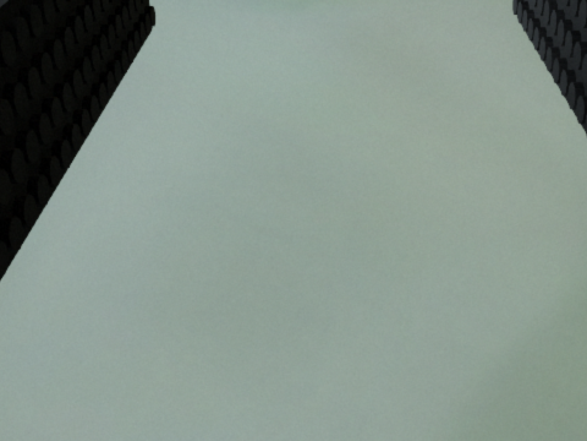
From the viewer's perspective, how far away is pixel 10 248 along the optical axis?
7.2cm

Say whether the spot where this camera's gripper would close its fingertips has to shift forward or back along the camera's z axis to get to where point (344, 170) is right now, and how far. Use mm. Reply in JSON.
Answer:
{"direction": "forward", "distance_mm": 26}

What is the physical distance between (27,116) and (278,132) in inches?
3.23

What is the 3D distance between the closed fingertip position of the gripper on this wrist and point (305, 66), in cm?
7.2

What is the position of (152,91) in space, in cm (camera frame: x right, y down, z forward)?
(-2.8, -2.5, 15.9)

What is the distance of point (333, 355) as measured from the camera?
0.408 ft

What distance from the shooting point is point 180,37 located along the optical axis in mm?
187

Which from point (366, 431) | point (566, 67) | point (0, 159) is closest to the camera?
point (0, 159)

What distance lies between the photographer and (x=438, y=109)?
188 millimetres

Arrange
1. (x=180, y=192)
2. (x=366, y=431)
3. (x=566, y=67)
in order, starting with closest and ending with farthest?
(x=566, y=67) → (x=366, y=431) → (x=180, y=192)

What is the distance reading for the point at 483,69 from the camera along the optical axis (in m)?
0.211

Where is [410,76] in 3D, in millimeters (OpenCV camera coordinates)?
(30, -36, 204)

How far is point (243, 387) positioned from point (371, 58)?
0.387ft

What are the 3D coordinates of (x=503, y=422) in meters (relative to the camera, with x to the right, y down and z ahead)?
(0.033, 0.031, 0.125)

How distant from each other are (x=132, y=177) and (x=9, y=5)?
0.067 m

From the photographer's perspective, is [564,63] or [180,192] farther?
[180,192]

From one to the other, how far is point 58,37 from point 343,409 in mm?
67

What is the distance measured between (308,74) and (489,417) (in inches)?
3.85

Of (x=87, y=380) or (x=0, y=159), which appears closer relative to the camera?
(x=0, y=159)

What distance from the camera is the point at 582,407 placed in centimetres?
12.9

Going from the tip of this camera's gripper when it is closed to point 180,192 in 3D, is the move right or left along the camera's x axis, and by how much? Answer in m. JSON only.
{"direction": "left", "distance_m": 0.025}

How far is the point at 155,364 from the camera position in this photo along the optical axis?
0.389 ft

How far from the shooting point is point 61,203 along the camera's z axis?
0.134 m

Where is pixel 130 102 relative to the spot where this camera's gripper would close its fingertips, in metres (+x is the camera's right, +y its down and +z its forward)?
(-0.037, 0.019, 0.029)

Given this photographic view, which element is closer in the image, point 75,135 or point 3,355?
point 75,135

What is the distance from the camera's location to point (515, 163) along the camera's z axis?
0.172 metres

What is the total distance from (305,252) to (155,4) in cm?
9.8
